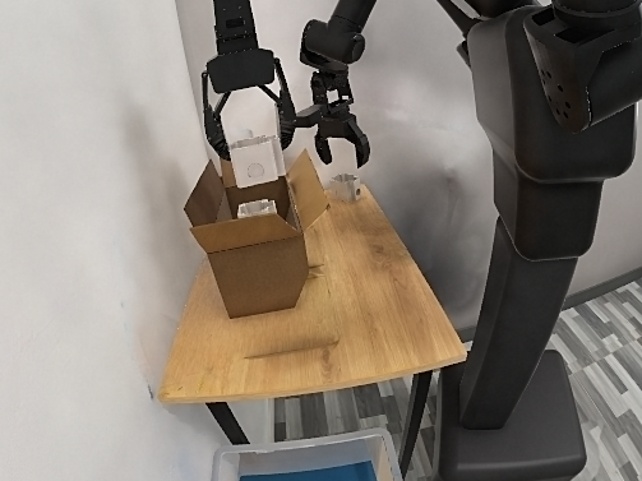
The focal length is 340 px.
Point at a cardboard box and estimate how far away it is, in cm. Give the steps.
Position in the image: (263, 258)
Edges: (197, 242), (315, 223)
Span in pixels = sqrt((315 - 197)^2 + (242 - 223)^2) = 120 px
True span: about 16.1 cm
Distance = focal length * true span / span in pixels = 340 * 16.1 / 120 = 45.6 cm
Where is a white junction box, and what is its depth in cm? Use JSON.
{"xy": [252, 167], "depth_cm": 43.3}
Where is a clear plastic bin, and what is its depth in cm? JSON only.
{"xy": [340, 444], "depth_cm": 53.4}
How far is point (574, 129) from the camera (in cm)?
23.2
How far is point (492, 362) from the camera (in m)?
0.59
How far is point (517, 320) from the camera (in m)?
0.52
